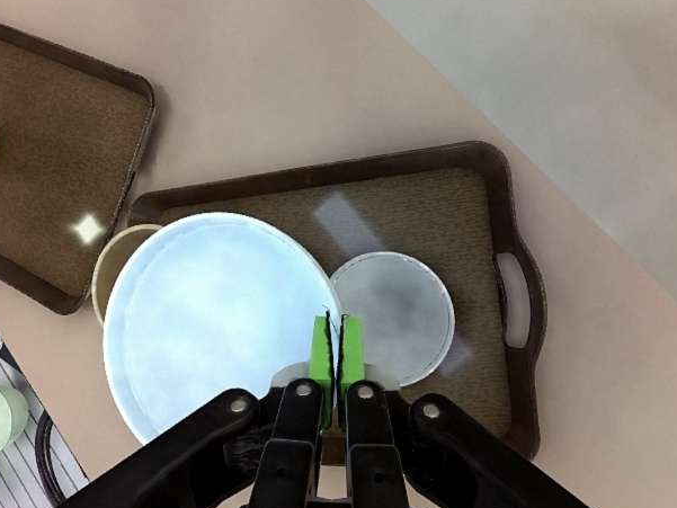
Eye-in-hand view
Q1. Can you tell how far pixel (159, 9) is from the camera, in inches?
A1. roughly 17.5 in

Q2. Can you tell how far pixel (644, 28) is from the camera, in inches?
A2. roughly 44.2 in

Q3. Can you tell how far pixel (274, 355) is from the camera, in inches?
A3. roughly 8.2 in

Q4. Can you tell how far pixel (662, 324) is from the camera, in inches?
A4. roughly 12.9 in

